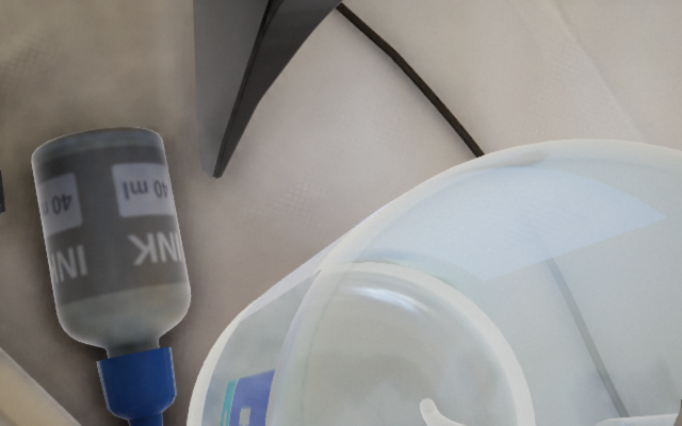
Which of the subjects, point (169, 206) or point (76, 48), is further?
point (76, 48)

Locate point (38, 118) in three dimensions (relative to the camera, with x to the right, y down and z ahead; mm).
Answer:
(-90, -28, 292)

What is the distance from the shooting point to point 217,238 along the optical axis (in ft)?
0.977

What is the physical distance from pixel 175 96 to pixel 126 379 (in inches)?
3.61

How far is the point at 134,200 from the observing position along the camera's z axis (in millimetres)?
259

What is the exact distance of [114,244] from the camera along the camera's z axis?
0.836 feet

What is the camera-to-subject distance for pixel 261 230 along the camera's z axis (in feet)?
0.989

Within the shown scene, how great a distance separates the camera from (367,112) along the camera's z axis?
0.318 m

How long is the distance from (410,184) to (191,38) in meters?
0.083

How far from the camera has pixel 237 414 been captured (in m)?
0.178

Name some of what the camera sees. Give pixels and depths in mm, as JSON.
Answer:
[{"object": "small bottle", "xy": [96, 182], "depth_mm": 256}, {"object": "black mouse cord", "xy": [362, 26], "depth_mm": 320}]

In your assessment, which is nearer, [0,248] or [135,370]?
[135,370]

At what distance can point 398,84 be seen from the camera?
1.057 feet

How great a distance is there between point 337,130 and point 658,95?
0.386 feet

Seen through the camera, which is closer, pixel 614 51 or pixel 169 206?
pixel 169 206

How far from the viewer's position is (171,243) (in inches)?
10.44

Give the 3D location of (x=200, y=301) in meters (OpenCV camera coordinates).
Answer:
(-0.042, 0.026, 0.293)

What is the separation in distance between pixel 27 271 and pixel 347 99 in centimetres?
11.2
